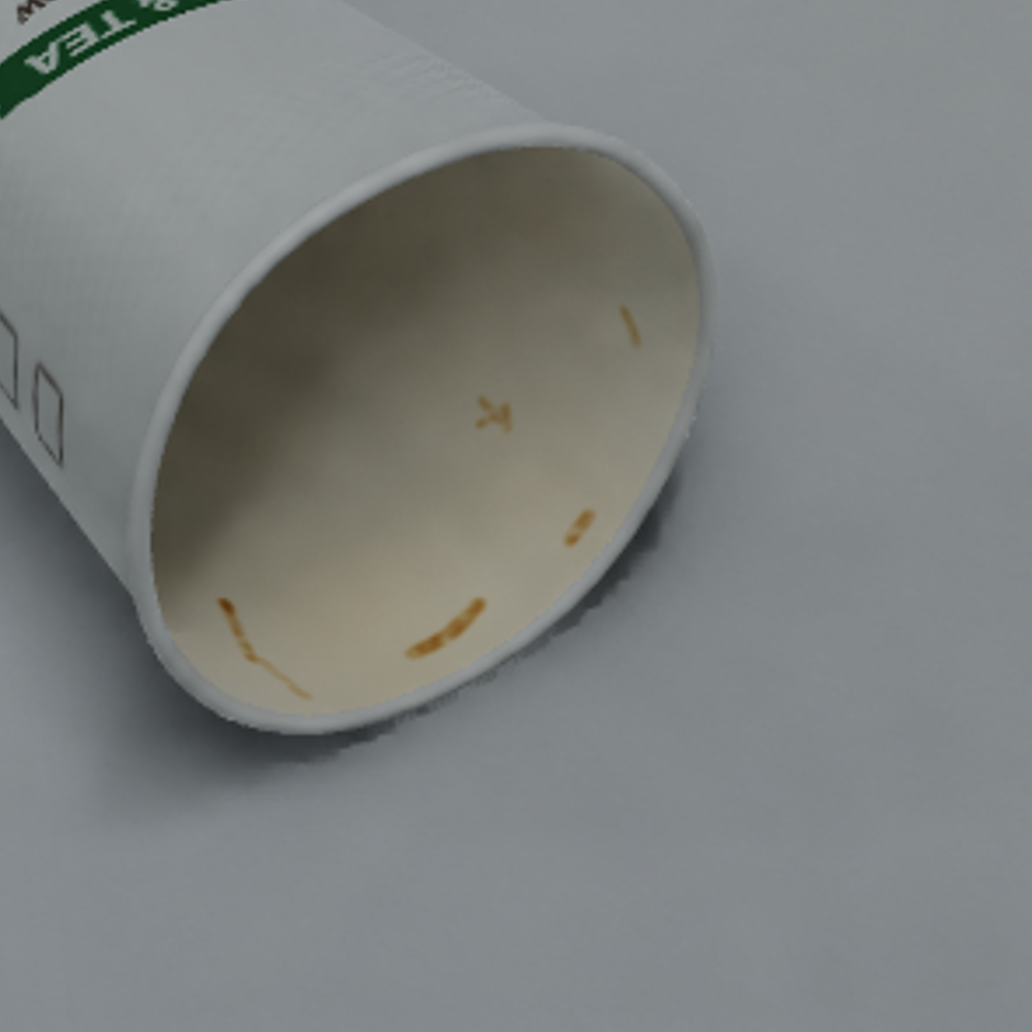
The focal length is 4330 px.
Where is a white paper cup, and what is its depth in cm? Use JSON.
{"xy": [54, 145], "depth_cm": 54.3}
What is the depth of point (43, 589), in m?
0.58
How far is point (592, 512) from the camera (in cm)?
56.7
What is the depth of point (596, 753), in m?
0.55
